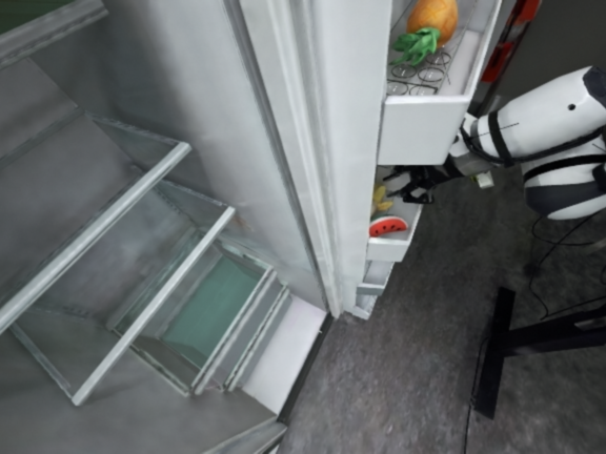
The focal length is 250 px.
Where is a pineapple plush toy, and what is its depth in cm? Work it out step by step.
Position in the image: (422, 22)
Edge pixels: (407, 24), (445, 44)
Apparent size = sqrt((445 - 407)^2 + (44 - 24)^2) = 43 px
Actual size: about 7.4 cm
Distance = focal length * actual size / apparent size = 250 * 7.4 / 43 = 43.0 cm
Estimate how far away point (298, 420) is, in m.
1.171
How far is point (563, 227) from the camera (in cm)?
150.0
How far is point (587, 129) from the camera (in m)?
0.310
